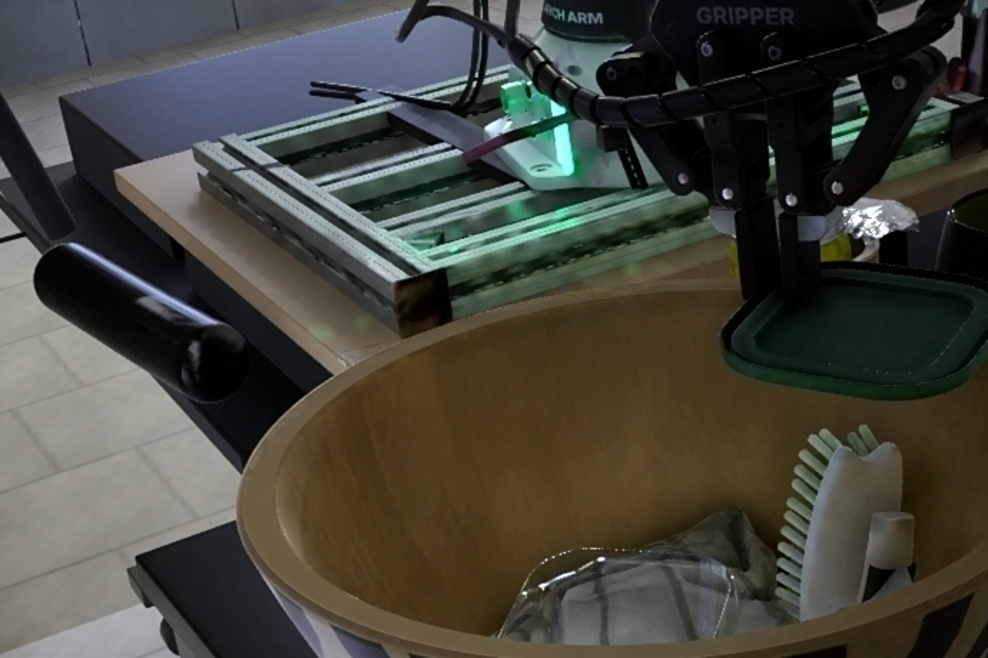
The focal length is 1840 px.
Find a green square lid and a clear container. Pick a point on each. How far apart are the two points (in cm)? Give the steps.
Green square lid: pixel (927, 326), depth ≈ 68.1 cm
Clear container: pixel (534, 615), depth ≈ 73.7 cm
Offset across the image ≈ 18.2 cm
Depth offset = 73.7 − 68.1 = 5.6 cm
Total distance = √(offset across the image² + depth offset²) = √(18.2² + 5.6²) = 19.0 cm
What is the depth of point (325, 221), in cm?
134.5
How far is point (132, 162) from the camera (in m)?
1.83
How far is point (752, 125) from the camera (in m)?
0.69
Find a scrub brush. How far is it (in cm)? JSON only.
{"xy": [828, 541], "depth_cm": 73.5}
